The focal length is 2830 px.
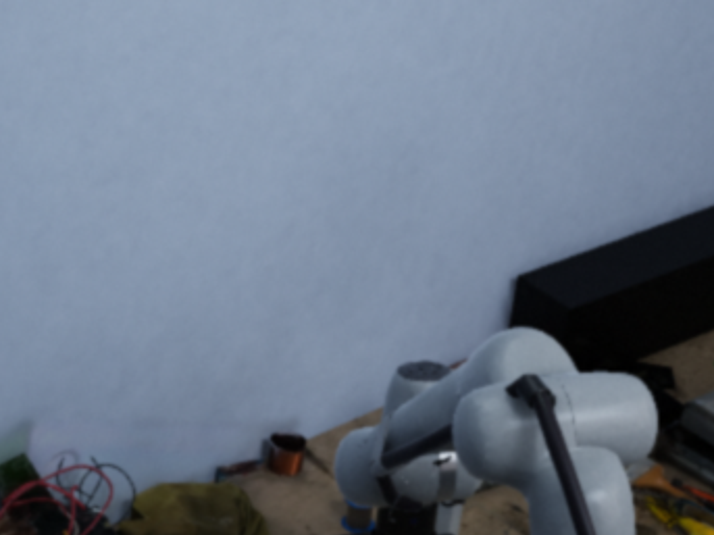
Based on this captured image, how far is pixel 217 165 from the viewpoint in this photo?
12.101ft

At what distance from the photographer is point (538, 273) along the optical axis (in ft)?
14.099

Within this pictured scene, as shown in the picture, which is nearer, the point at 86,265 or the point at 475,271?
the point at 86,265

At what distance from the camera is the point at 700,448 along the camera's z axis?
13.642 feet

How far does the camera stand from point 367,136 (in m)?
3.889

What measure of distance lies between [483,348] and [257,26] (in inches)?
28.25

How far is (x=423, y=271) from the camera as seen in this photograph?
4.125m

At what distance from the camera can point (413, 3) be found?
3833mm

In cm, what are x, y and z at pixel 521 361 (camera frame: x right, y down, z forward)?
(17.8, 10.1, 305.1)

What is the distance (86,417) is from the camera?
12.206 feet

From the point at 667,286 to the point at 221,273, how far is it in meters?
0.874

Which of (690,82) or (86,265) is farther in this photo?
(690,82)

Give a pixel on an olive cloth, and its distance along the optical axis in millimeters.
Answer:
[192,519], 3796 millimeters

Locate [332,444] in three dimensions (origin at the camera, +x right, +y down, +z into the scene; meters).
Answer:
(-0.036, 0.256, 4.095)

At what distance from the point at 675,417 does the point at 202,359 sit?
0.809 m

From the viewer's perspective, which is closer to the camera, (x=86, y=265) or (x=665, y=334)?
(x=86, y=265)

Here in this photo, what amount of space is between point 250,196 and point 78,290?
11.70 inches

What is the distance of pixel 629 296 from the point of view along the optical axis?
4307mm
